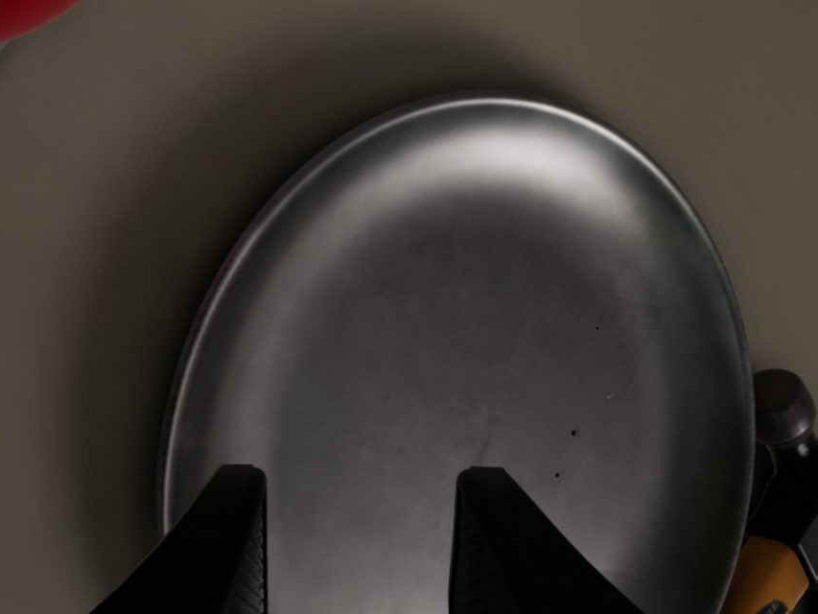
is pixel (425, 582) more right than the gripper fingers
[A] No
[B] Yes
B
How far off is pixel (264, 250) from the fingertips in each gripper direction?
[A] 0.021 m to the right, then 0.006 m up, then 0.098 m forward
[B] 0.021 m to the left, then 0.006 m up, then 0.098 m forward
B
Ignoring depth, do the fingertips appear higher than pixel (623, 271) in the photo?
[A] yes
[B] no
B
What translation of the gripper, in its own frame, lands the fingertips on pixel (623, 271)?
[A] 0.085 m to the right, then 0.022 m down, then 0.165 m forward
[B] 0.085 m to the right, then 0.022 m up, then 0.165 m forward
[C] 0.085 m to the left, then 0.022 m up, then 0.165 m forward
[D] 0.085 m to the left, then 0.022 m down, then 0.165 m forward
A
